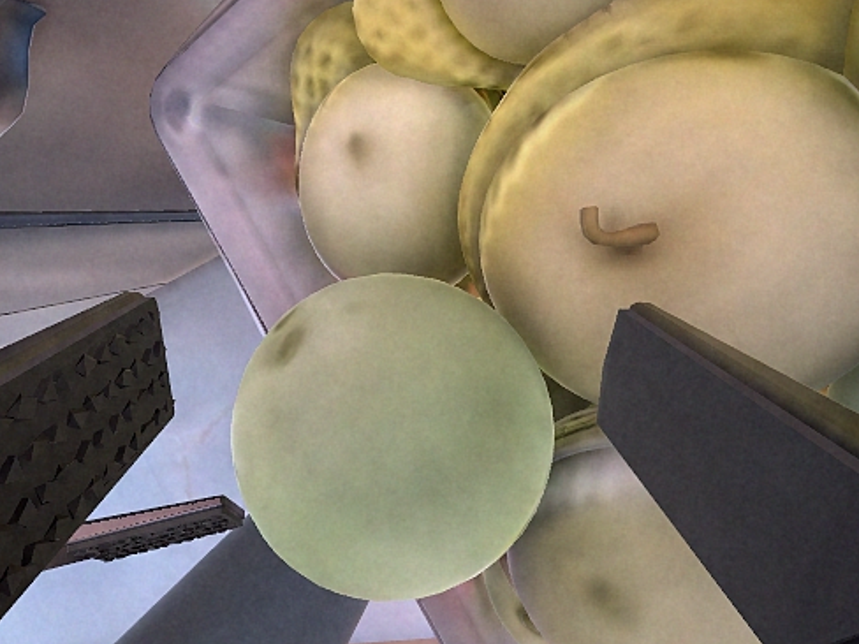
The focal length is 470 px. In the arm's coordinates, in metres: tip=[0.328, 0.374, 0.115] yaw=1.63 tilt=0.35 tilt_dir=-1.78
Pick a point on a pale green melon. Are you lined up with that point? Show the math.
Pale green melon: at (370, 440)
Where the gripper would land: (429, 326)
Offset right in the image ≈ -0.006 m
Offset up in the image ≈ -0.022 m
Image right, in the arm's axes = (cos(yaw), sin(yaw)) = (cos(1.63), sin(1.63)) = (-0.059, 0.998)
Image up, in the arm's axes = (-sin(yaw), cos(yaw)) = (-0.998, -0.059)
Move = offset right · image right + offset up · image up = -0.006 · (-0.059, 0.998) + (-0.022) · (-0.998, -0.059) = (0.022, -0.005) m
Target = tip + move = (0.328, 0.374) + (0.022, -0.005) = (0.350, 0.369) m
Distance to move = √(0.022² + (-0.005)²) = 0.023 m
Lined up (within 0.02 m)? 0.023 ≥ 0.02, so no
